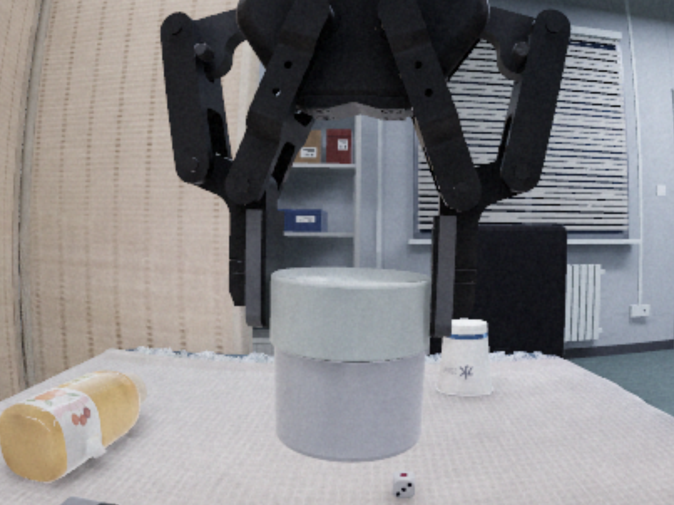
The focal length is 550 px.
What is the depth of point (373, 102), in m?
0.165
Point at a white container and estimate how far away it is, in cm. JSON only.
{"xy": [460, 368], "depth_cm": 61.0}
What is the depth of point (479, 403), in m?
0.578
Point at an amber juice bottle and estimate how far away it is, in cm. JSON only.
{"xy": [59, 440], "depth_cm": 31.9}
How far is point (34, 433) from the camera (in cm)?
31.1
